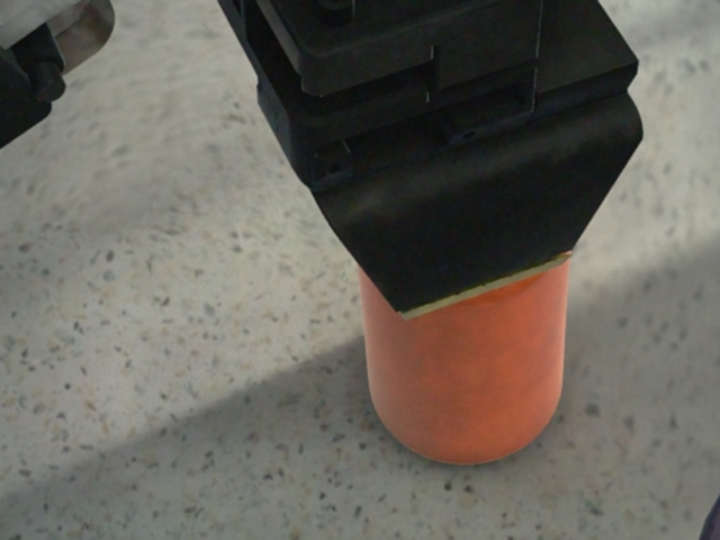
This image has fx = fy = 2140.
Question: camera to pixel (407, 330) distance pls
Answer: It's about 50.7 centimeters away.

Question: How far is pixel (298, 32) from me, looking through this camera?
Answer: Close to 34.4 centimeters.

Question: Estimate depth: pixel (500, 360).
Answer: Its depth is about 51.5 centimeters.

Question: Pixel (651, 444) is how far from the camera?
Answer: Approximately 56.5 centimeters.

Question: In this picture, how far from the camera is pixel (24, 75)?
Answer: Around 35.0 centimeters.

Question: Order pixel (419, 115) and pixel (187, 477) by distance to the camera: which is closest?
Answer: The nearer one is pixel (419, 115).

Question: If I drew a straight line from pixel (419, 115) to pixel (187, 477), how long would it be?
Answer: Looks like 22.0 centimeters.

